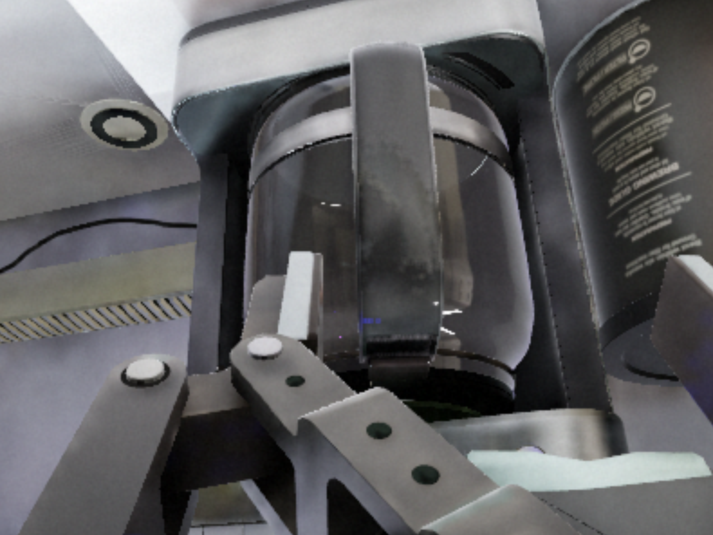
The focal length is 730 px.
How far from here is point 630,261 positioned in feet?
1.168

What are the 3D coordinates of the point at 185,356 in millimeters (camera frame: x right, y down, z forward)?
(-173, 90, 732)

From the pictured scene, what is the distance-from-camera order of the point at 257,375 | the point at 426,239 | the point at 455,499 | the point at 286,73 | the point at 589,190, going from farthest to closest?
the point at 589,190 > the point at 286,73 > the point at 426,239 > the point at 257,375 > the point at 455,499

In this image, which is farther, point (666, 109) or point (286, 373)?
point (666, 109)

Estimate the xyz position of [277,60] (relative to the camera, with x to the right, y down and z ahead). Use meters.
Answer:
(-0.040, -0.104, 0.362)

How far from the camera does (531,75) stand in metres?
0.366

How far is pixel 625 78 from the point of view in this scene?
0.381 metres

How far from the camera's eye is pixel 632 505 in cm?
8.9

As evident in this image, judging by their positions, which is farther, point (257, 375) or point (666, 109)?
point (666, 109)

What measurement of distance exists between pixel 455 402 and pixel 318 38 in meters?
0.189

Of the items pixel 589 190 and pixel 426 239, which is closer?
pixel 426 239

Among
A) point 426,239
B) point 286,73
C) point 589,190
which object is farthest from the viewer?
point 589,190

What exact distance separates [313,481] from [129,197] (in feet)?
2.615

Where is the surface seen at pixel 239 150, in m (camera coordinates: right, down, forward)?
(-0.068, -0.068, 0.421)

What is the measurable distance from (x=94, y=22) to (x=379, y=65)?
0.193 meters

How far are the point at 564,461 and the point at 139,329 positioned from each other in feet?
2.340

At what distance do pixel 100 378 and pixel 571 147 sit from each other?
0.540 m

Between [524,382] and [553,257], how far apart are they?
0.279 feet

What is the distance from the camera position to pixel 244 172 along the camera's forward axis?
1.444 ft

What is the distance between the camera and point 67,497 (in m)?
0.086

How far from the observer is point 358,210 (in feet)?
0.849

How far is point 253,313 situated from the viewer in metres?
0.136

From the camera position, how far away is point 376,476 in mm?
82
